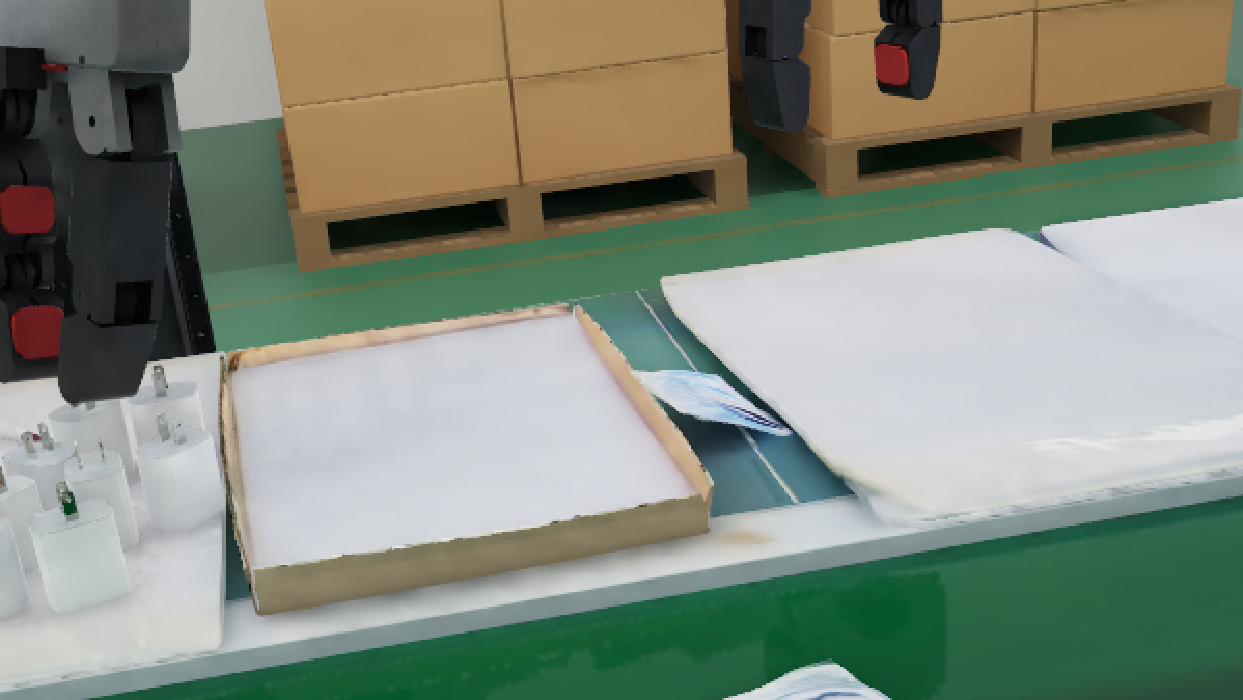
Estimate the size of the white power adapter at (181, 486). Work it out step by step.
Actual size ≈ 5.8 cm
Edge pixels: (170, 429), (190, 529)
Apparent size = √((190 − 170)² + (529 − 429)²) = 102 px
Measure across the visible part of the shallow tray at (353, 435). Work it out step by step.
Actual size ≈ 26.3 cm
Edge pixels: (226, 487), (663, 410)
Apparent size = √((663 − 226)² + (487 − 410)²) = 444 px
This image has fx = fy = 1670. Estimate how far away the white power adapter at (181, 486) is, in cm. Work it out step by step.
Depth = focal length × actual size ÷ apparent size = 1670 × 5.8 ÷ 102 = 95.0 cm
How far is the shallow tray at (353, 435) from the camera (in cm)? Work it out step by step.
Depth = focal length × actual size ÷ apparent size = 1670 × 26.3 ÷ 444 = 98.9 cm
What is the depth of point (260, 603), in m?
0.855
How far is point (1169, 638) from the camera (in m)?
0.787
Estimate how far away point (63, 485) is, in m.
0.850
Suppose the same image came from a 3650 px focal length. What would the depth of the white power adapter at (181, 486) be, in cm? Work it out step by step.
Depth = focal length × actual size ÷ apparent size = 3650 × 5.8 ÷ 102 = 207.5 cm
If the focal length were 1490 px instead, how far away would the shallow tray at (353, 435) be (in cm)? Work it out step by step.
Depth = focal length × actual size ÷ apparent size = 1490 × 26.3 ÷ 444 = 88.3 cm
